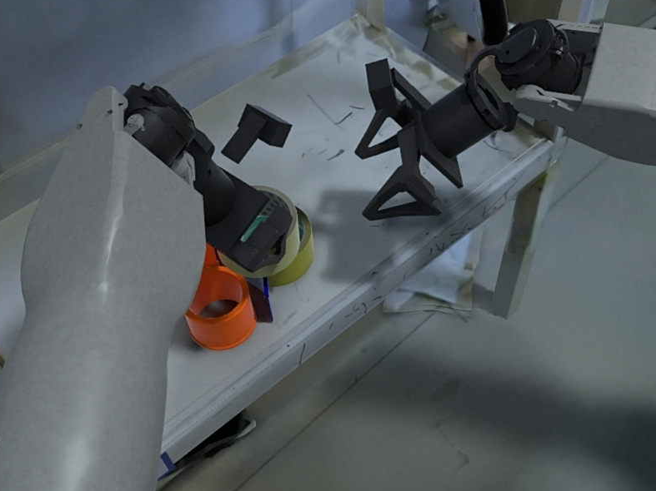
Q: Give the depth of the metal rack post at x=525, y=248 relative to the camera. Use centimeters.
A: About 120.1cm.
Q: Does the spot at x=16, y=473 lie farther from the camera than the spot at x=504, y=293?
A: No.
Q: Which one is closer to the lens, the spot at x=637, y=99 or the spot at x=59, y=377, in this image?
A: The spot at x=59, y=377.
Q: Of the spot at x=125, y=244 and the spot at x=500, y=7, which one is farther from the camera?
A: The spot at x=500, y=7.
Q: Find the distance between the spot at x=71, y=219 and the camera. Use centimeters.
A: About 51.5cm.
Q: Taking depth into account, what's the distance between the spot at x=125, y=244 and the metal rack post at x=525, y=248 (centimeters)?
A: About 83.3cm.
